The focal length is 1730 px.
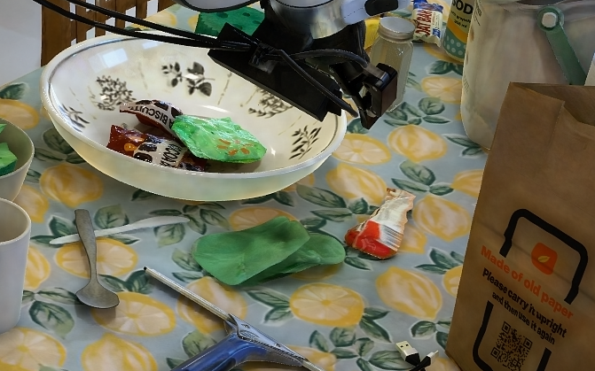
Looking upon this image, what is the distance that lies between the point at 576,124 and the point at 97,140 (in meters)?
0.606

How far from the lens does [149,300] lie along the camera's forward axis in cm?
162.8

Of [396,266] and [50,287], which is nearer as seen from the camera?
[50,287]

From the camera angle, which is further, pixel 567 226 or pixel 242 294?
pixel 242 294

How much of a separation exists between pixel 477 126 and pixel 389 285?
13.70 inches

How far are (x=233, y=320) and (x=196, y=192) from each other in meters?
0.188

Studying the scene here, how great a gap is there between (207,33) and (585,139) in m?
0.754

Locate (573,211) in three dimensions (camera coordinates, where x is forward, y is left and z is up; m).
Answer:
(1.476, -0.235, -0.022)

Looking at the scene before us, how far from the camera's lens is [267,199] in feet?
6.004

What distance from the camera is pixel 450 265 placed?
1.771 meters

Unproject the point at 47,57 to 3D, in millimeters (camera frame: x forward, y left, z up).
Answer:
(2362, 343, 175)

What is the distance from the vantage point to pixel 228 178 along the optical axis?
1.711 m

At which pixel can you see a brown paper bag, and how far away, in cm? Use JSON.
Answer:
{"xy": [581, 329], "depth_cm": 148.0}

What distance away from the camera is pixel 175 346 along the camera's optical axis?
61.84 inches

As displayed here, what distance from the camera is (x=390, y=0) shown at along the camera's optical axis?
158.3 cm

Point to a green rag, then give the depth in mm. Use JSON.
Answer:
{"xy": [295, 248], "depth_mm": 1668}

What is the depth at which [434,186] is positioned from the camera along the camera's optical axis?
75.29 inches

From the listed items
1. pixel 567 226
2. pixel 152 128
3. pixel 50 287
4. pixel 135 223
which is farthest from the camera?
pixel 152 128

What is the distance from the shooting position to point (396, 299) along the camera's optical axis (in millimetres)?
1701

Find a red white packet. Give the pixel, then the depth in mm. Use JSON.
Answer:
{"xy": [372, 232], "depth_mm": 1773}
